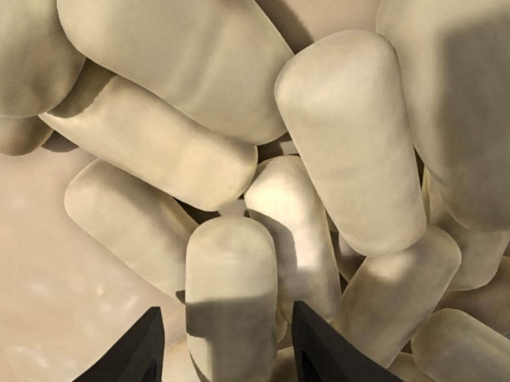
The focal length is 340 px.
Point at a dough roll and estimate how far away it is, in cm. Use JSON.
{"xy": [218, 354], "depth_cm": 10.1}
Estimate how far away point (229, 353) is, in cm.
10.0
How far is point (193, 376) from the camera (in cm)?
13.9
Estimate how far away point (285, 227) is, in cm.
10.2
